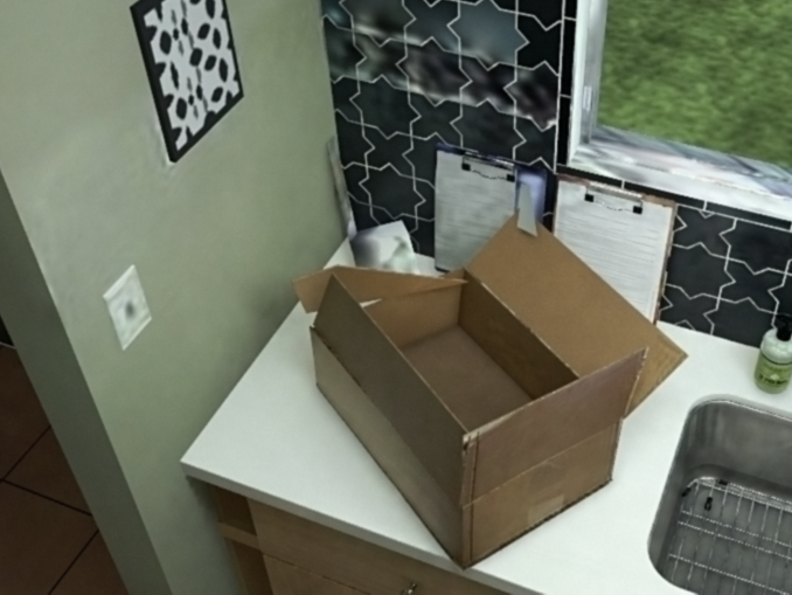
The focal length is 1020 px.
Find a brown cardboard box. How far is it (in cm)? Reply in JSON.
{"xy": [497, 438], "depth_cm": 147.7}
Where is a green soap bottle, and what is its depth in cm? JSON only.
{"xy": [773, 357], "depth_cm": 184.9}
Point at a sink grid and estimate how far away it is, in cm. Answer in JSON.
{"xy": [708, 502], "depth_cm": 198.4}
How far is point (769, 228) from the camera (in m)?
1.808
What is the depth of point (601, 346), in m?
1.731
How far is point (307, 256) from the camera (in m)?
2.077
